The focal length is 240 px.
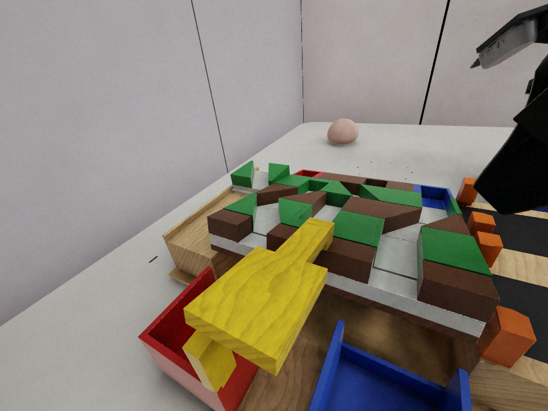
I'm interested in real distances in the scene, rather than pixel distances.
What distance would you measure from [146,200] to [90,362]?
21.2cm

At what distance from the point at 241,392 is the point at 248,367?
1.4cm

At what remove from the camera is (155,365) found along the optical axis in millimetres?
171

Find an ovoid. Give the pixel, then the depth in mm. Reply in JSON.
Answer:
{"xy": [343, 133], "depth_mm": 508}

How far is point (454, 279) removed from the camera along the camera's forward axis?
11.5 cm

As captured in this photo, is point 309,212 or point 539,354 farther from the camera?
point 309,212

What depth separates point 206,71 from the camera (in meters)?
0.399

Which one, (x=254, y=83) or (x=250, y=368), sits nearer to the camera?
(x=250, y=368)

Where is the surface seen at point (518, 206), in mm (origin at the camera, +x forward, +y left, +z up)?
(113, -117, 0)

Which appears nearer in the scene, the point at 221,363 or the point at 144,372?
the point at 221,363

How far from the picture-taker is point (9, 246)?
8.89 inches

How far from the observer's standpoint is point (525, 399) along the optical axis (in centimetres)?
11.7

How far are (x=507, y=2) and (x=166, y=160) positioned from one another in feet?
2.346

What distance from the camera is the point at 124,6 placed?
0.272 m

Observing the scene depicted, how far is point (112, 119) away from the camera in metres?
0.283

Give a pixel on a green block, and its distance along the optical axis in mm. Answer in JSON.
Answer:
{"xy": [458, 244], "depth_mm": 145}

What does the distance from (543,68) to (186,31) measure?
407 millimetres

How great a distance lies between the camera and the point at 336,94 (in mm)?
698

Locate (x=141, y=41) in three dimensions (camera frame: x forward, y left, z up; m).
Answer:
(0.295, 0.166, 0.206)
